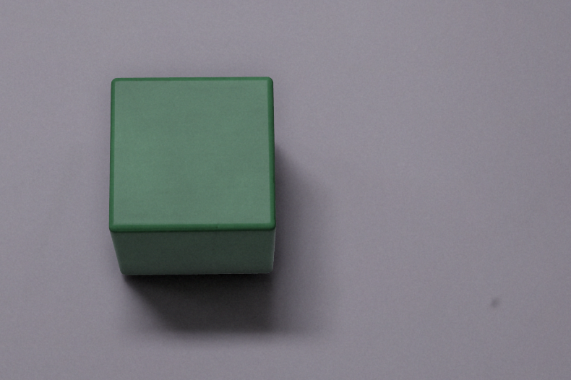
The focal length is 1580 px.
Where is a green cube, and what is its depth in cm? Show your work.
Position in the image: (189, 145)
Endpoints: (110, 176), (275, 175)
Apparent size = sqrt((275 - 110)^2 + (176 - 175)^2) = 165 px
Real size ≈ 4.0 cm
Depth = focal length * real size / apparent size = 1580 * 4.0 / 165 = 38.3 cm
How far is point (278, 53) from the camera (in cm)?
43.7
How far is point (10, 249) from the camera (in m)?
0.42
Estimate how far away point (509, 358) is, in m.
0.41
